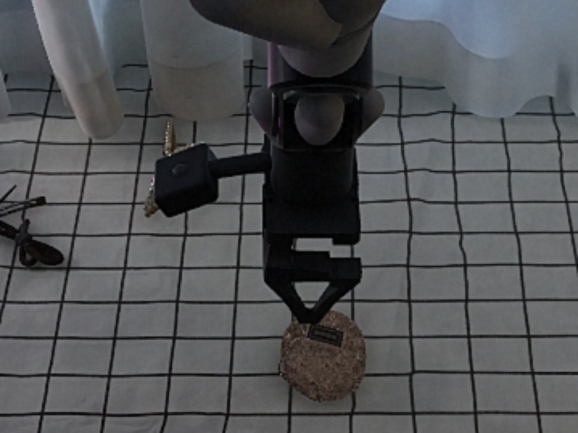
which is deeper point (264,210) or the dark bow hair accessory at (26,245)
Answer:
dark bow hair accessory at (26,245)
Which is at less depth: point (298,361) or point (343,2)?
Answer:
point (343,2)
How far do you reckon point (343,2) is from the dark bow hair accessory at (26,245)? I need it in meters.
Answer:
0.655
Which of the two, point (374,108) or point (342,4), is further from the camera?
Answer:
point (374,108)
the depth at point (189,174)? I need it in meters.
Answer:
1.084
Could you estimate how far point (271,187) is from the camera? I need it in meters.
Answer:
1.097
